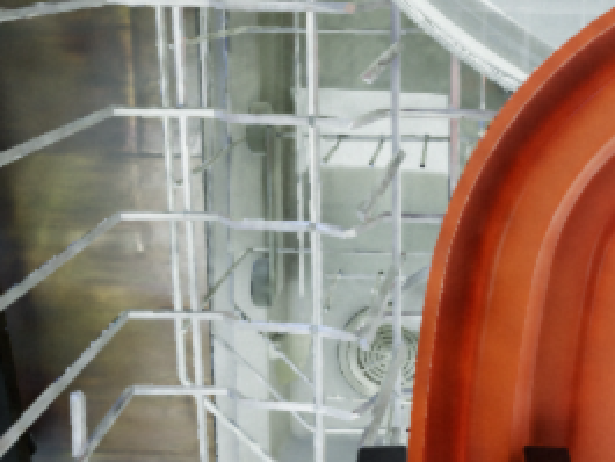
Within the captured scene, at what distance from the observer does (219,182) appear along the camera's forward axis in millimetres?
752

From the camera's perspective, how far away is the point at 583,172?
0.129m

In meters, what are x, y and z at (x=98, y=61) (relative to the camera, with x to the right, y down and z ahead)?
(-0.187, -0.154, 0.926)

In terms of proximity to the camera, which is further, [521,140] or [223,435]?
[223,435]

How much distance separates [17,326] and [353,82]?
1.539 feet

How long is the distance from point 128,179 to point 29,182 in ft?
0.309

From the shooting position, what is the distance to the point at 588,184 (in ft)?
0.448

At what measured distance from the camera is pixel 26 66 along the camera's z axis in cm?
93.7

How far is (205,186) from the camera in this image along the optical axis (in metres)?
0.757

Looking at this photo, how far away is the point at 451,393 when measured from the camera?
0.141m

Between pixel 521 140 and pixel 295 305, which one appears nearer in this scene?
pixel 521 140

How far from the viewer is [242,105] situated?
705 mm

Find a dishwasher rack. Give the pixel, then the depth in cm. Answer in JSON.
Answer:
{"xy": [272, 272], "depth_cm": 68.7}

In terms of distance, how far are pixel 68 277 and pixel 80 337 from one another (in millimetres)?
63

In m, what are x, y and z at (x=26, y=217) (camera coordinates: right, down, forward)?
(-0.263, -0.014, 0.978)

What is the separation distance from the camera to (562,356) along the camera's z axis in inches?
5.68

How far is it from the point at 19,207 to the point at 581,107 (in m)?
0.904
